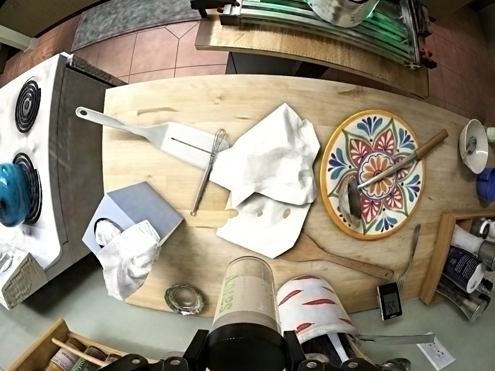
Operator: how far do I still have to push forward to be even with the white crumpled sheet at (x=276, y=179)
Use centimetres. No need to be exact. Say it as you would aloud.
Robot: Twenty-five centimetres
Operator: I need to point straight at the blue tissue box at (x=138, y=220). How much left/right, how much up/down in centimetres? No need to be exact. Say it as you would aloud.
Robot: Left: sixteen centimetres; up: eight centimetres
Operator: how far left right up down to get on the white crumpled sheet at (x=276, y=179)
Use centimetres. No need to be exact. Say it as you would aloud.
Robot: Right: five centimetres; up: sixteen centimetres
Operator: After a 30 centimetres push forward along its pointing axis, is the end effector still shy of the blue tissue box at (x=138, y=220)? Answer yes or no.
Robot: No
